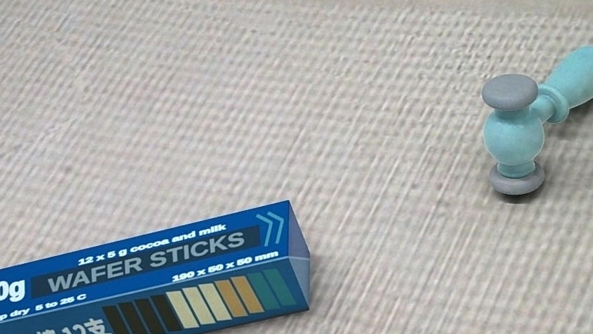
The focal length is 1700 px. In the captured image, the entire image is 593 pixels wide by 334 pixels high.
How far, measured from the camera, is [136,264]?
1.053 m

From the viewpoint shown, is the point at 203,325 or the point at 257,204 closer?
the point at 203,325

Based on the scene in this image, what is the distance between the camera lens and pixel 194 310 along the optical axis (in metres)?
1.050

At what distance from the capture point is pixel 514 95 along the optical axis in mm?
1032

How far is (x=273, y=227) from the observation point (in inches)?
41.07

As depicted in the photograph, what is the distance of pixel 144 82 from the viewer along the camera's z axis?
4.167ft

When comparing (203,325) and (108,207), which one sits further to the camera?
(108,207)

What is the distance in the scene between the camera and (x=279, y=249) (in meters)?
1.028

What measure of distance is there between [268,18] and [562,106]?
288mm

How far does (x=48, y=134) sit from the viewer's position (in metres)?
1.257

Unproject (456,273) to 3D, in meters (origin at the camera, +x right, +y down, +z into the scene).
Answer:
(0.099, 0.065, 1.044)

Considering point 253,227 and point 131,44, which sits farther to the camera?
point 131,44

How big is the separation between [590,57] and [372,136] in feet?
0.513

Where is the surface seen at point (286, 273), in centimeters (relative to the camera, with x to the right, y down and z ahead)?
(-0.6, 6.5, 103.1)

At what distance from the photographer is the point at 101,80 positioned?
1287 millimetres

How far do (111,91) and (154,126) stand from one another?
0.063 meters

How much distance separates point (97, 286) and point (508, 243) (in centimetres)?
25.6
